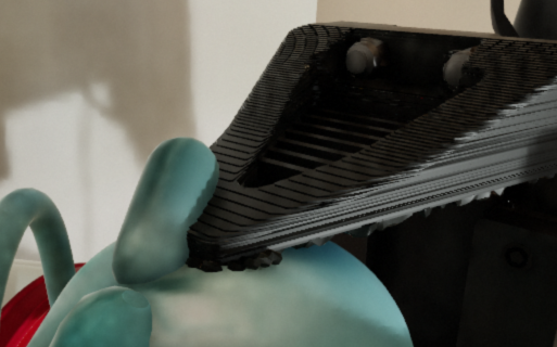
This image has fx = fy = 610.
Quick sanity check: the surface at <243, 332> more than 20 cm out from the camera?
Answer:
No.
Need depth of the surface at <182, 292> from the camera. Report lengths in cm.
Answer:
That's 7.3 cm.
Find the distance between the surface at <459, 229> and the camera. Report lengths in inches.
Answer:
5.6 in, roughly.
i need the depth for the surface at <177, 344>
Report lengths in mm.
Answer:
Maybe 69 mm.
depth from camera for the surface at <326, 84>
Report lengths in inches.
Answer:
That's 5.1 in.
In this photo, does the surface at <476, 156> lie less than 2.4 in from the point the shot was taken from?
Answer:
No.
